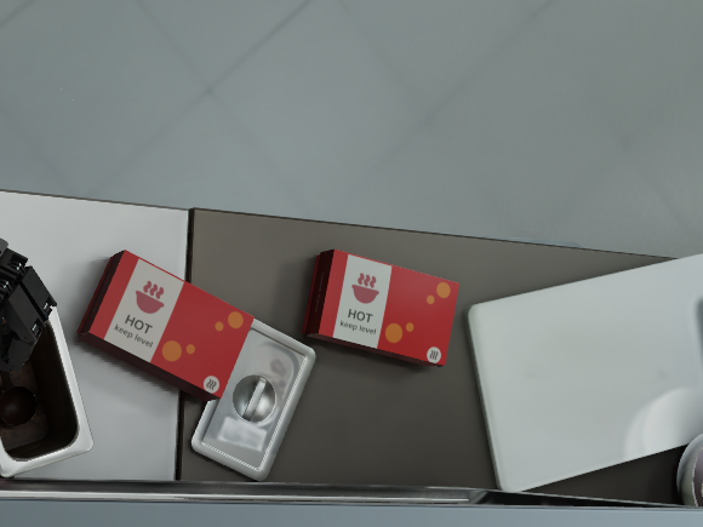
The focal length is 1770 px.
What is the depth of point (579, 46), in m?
3.33
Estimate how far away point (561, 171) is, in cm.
329.8
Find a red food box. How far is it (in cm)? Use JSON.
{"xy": [190, 320], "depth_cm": 204.9}
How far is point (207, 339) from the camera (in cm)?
205.7
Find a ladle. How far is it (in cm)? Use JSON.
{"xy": [16, 413], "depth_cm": 199.6}
